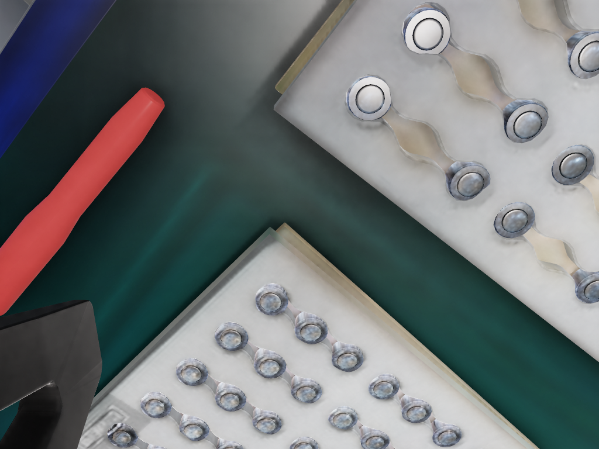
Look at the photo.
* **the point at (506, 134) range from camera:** 142 mm.
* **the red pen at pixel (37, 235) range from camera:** 164 mm.
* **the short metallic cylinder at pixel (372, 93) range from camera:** 136 mm.
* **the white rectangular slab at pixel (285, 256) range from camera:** 173 mm.
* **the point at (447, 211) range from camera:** 151 mm.
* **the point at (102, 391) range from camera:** 201 mm.
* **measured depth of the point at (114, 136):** 154 mm.
